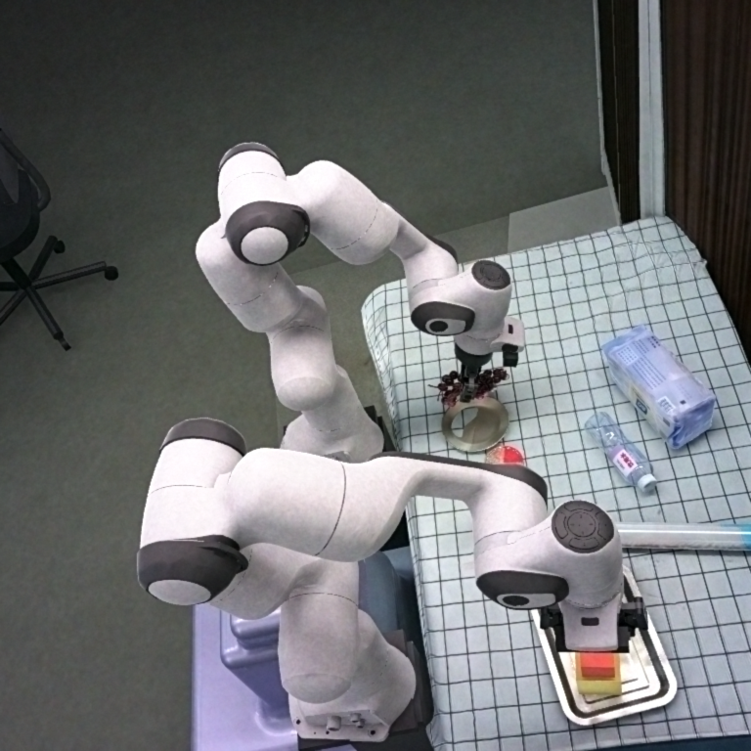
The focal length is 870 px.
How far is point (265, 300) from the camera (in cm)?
138.6
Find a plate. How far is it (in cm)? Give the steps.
Pixel: (471, 439)
Edge pixels: (441, 429), (509, 419)
Size in the image = sqrt((509 - 441)^2 + (429 - 419)^2) = 69 px
True size ≈ 14.0 cm
Depth = focal length * true size / size in the image = 870 * 14.0 / 69 = 176.5 cm
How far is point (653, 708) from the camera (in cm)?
138.2
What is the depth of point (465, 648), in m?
1.509
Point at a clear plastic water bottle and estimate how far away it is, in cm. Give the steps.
Pixel: (632, 455)
Edge pixels: (592, 415), (642, 477)
Size in the image = sqrt((642 - 592)^2 + (477 - 415)^2) = 80 px
True size ≈ 15.5 cm
Depth = focal length * true size / size in the image = 870 * 15.5 / 80 = 168.6 cm
